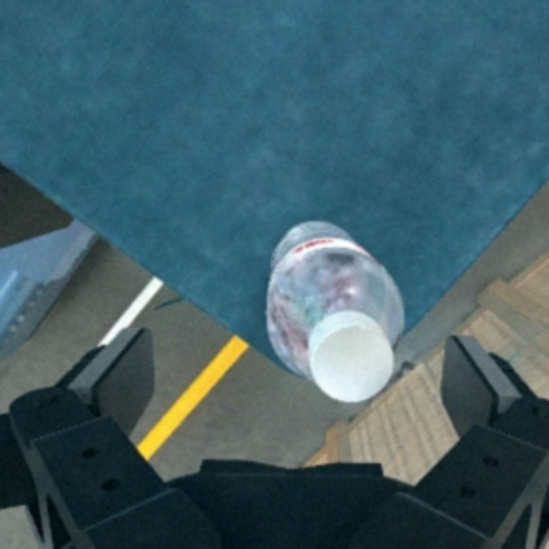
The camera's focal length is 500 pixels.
what sideways move puts the gripper in line with the clear water bottle at pixel (x=321, y=277) (centimeters)?
0.8 cm to the right or so.
Which way must you shift to be aligned with the point at (x=422, y=96): left or right?
Easy: right.
to reach the point at (x=275, y=185) the gripper should move how much each direction in its frame
Report lengths in centimeters.
2.3 cm to the left, 2.4 cm up and 24.3 cm forward in the hand's frame.
wrist cam: the point at (x=422, y=96) above or below the jaws' center line, how far
Report lengths in centimeters.
Move 8.9 cm up.
What advance is still needed to bring the fingertips level with the clear water bottle at pixel (x=321, y=277) (centimeters)?
7.8 cm along the approach axis.
